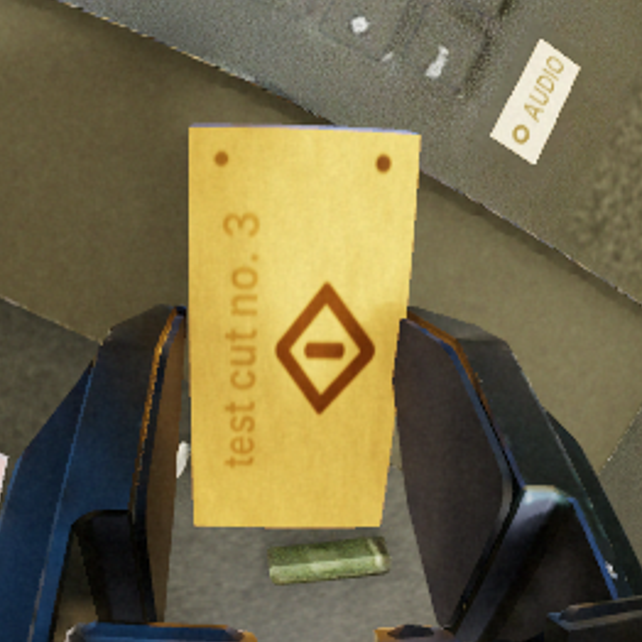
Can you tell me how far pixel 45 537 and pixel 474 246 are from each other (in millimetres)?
128

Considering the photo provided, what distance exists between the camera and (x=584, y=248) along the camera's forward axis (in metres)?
0.15

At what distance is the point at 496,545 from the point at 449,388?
0.02m

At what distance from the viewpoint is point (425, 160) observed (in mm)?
139

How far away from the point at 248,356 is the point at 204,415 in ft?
0.04

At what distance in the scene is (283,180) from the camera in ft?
0.31

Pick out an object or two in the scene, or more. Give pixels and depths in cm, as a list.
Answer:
- engraved wooden tag [292, 207]: 9.5 cm
- small green rod [297, 562]: 19.4 cm

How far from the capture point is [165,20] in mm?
123

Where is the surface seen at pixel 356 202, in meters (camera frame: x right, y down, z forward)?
(0.005, -0.017, 0.096)

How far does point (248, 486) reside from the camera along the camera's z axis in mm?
111

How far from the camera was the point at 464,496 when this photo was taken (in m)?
0.07

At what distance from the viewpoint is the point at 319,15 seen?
12.7 centimetres

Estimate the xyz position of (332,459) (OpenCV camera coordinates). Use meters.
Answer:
(0.002, 0.023, 0.111)

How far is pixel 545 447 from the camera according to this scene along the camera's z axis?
0.07 metres
